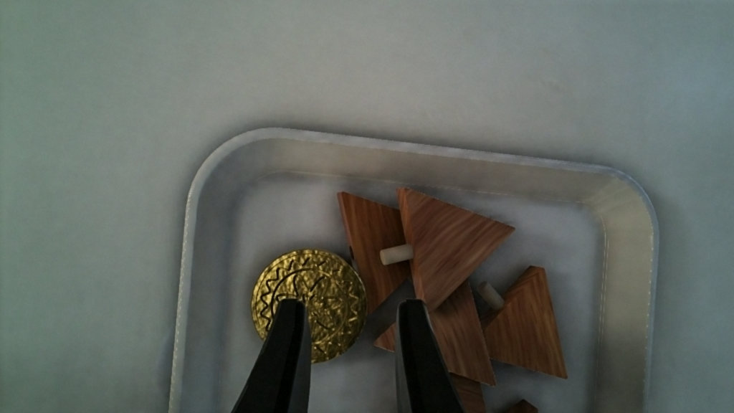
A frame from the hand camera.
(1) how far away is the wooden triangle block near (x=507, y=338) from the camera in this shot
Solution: 17.5 cm
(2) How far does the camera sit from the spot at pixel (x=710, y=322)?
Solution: 21.3 cm
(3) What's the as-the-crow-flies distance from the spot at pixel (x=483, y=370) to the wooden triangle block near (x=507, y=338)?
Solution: 2.0 cm
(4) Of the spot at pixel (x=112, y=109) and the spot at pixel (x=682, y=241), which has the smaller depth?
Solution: The spot at pixel (x=112, y=109)
